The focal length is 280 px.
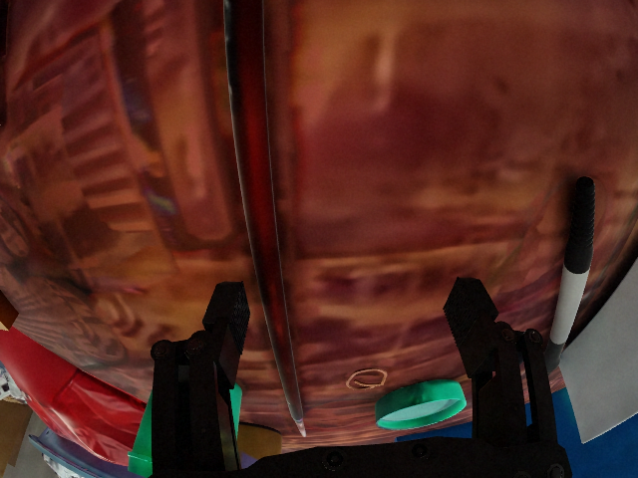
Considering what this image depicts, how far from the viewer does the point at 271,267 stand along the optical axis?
0.271 ft

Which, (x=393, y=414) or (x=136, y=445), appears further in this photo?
(x=393, y=414)

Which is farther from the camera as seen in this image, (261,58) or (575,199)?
(575,199)

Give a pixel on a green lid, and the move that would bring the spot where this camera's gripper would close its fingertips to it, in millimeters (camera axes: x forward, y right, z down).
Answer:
(426, 408), offset (78, 68, 107)

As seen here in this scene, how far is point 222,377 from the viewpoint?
0.223 feet

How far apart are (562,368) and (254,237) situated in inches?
8.98

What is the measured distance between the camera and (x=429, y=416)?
18.2 centimetres

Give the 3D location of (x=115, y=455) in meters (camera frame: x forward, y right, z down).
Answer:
(0.176, -0.214, 0.228)

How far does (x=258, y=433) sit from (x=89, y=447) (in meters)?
0.206

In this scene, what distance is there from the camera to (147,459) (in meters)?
0.086

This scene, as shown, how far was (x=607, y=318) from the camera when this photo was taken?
0.102 meters

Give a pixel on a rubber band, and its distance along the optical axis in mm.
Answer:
(372, 368), 138 mm

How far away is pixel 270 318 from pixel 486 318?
73mm

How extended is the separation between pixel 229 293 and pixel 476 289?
0.078 m

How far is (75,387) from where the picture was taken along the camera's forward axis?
6.62 inches

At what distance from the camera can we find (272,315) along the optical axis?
96mm

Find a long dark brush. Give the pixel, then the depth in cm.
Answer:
[242, 55], 4.9 cm

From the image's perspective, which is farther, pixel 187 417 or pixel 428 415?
pixel 428 415

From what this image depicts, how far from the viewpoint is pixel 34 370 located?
152 millimetres

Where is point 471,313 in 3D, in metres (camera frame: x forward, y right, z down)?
(0.076, 0.047, 0.023)
